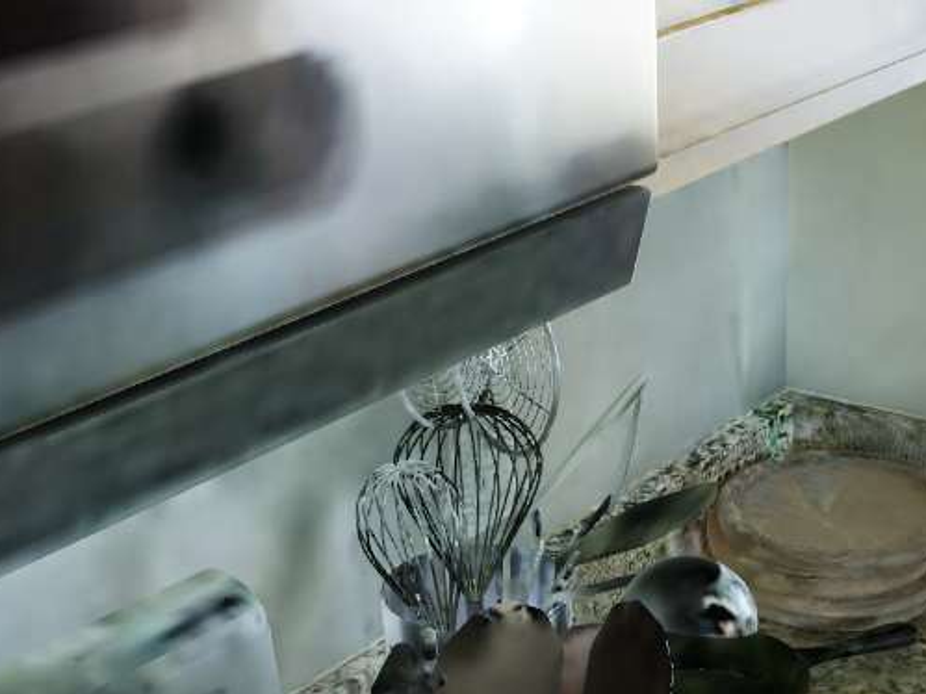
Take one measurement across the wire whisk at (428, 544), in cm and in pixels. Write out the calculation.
True span: about 6.4 cm
Endpoints: (360, 544), (467, 544)
Span in the image = 467 - 360 = 107 px
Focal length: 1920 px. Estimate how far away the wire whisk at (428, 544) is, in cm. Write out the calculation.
Distance from the camera = focal length * true span / span in the image = 1920 * 6.4 / 107 = 114.8 cm
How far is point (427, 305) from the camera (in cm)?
65.3
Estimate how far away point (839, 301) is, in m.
1.63
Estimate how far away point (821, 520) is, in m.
1.52
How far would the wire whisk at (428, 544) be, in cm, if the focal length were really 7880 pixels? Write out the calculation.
Distance from the camera = focal length * true span / span in the image = 7880 * 6.4 / 107 = 471.3 cm
